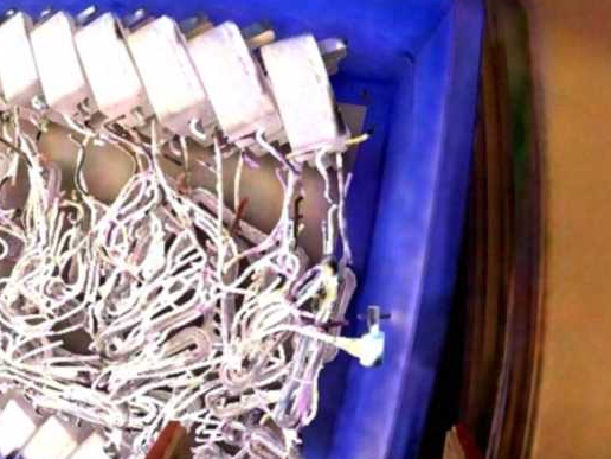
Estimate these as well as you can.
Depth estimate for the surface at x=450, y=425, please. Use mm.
Around 256 millimeters
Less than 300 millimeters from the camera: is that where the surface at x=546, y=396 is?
Yes
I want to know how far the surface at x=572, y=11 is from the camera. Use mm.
Around 196 millimeters
